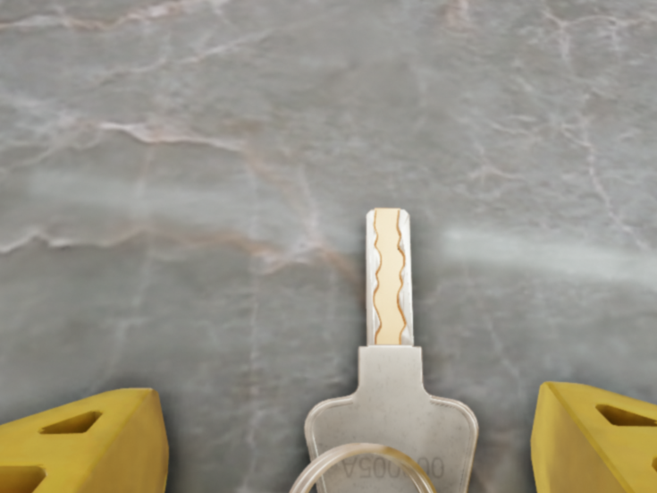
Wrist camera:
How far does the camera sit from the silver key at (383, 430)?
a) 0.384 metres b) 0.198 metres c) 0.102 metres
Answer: c
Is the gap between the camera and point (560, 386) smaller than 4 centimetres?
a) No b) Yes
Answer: a
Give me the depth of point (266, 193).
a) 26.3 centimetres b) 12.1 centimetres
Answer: b
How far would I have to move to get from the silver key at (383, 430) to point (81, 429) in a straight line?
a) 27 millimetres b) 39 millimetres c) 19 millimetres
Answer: b
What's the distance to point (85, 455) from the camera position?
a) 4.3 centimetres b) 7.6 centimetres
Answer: b
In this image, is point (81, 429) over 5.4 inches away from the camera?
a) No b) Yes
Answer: a
